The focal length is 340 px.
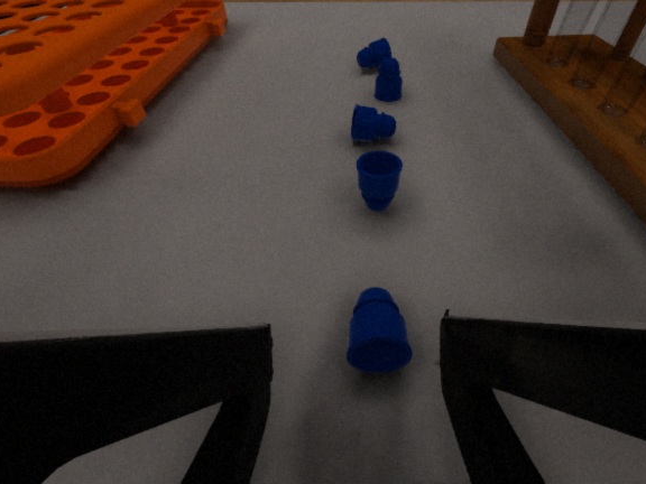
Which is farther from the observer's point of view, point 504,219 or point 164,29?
point 164,29

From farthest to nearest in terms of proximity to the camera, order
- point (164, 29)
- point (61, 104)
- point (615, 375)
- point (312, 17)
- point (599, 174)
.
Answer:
1. point (312, 17)
2. point (164, 29)
3. point (61, 104)
4. point (599, 174)
5. point (615, 375)

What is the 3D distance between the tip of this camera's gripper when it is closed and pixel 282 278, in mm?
46

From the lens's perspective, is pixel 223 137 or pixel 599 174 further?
pixel 223 137

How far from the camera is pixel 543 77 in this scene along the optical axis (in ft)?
0.583

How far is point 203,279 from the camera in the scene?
0.387ft

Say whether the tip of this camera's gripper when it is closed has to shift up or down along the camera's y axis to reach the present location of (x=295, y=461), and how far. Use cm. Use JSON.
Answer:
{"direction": "down", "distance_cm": 2.7}

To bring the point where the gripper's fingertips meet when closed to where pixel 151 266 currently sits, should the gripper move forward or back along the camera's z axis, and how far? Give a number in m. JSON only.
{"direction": "forward", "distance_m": 0.047}

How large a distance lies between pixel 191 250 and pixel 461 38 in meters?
0.262

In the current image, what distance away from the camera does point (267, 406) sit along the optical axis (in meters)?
0.070

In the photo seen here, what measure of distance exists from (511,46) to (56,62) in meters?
0.243

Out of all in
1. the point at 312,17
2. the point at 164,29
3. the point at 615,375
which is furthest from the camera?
the point at 312,17

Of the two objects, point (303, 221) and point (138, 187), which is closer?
point (303, 221)

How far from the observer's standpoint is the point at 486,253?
11.5 cm

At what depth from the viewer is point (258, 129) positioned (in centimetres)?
18.3

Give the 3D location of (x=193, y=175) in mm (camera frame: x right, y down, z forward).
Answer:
(-57, -30, 159)

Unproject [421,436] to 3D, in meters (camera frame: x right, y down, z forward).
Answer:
(0.024, 0.046, 0.080)

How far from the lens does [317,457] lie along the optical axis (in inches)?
3.12

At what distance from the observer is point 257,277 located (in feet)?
0.382

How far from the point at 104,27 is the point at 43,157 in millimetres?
72

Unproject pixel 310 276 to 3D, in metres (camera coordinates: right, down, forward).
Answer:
(-0.004, 0.011, 0.115)

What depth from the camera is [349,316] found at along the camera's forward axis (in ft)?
0.339

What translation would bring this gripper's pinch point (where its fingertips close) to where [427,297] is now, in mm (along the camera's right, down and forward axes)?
(25, -6, 29)

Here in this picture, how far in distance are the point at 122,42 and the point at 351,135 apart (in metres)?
0.123

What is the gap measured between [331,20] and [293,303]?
0.970 feet

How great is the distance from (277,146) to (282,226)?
5.7 centimetres

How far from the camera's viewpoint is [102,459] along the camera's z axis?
84 millimetres
